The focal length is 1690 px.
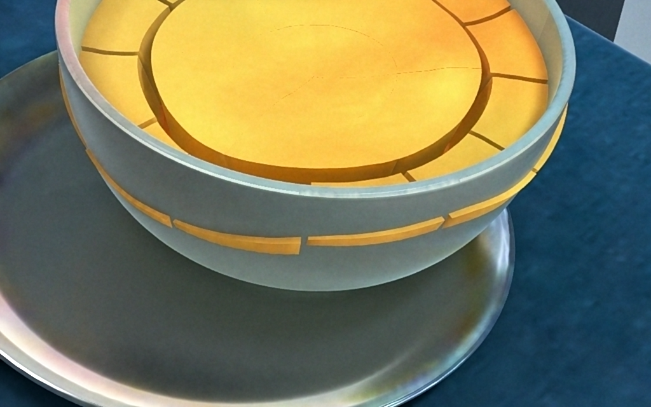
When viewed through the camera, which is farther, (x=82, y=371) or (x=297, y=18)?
(x=297, y=18)

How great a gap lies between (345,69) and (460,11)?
35mm

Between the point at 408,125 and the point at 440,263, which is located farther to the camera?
the point at 440,263

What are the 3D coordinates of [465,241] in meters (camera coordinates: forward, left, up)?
(0.375, -0.031, -0.008)

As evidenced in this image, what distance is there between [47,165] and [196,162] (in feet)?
0.301

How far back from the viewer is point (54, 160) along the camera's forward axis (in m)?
0.425

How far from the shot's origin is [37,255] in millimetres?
400

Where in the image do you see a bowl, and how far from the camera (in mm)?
[189,185], 347 mm

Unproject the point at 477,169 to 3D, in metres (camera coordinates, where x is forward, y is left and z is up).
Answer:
(0.351, -0.032, 0.007)

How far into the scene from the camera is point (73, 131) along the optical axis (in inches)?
17.09

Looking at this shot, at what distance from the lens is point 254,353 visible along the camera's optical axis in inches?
15.09

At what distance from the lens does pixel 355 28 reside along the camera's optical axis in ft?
1.336

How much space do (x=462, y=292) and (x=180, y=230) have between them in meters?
0.077

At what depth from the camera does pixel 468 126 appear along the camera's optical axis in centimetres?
39.1

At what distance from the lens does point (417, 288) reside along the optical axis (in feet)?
1.327

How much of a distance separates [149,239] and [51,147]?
41mm

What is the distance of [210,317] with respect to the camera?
0.390 meters

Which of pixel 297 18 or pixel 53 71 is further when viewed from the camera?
pixel 53 71
